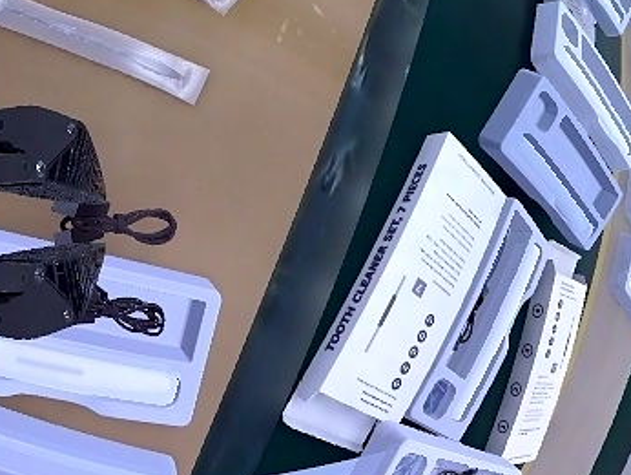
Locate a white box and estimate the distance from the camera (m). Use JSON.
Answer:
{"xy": [418, 249], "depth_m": 0.349}

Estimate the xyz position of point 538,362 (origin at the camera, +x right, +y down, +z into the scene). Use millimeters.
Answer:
(271, 138, 461)

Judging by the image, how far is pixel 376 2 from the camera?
0.35 m

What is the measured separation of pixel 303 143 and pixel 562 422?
0.61 metres

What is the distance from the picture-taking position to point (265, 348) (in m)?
0.31

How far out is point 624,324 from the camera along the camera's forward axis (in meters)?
0.68

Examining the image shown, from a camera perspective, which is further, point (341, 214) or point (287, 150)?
point (341, 214)

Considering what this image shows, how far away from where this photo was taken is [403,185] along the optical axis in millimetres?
376

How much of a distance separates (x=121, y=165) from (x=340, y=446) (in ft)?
0.98

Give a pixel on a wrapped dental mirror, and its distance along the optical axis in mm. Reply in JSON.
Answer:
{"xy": [148, 63], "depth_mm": 252}

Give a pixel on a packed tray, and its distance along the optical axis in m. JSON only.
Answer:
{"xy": [391, 450], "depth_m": 0.316}

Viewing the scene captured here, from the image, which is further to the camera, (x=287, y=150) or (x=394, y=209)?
(x=394, y=209)

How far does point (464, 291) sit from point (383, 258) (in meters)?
0.10

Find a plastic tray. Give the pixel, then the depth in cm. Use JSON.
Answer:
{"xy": [186, 313], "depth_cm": 28.1}

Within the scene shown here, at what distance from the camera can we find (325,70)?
0.33m

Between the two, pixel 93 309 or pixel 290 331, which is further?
pixel 290 331

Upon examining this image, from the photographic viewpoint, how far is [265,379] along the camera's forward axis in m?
0.32

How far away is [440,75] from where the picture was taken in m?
0.39

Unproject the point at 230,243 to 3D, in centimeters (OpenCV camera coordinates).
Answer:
(-5.8, 0.4, 29.7)

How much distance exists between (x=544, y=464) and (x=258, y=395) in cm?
55.4

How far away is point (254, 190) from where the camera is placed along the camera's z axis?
0.994 ft
